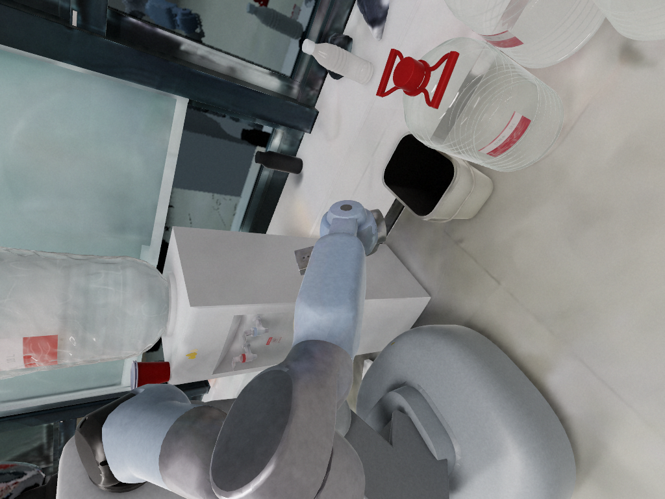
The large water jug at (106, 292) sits 75.7 cm from the camera.
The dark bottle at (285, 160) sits 127.1 cm from the camera.
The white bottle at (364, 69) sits 98.4 cm from the camera.
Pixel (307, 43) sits 89.2 cm from the camera.
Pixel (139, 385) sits 84.8 cm from the camera.
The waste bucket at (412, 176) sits 123.5 cm from the camera.
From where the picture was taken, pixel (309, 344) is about 35.3 cm away.
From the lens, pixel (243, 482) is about 23.5 cm away.
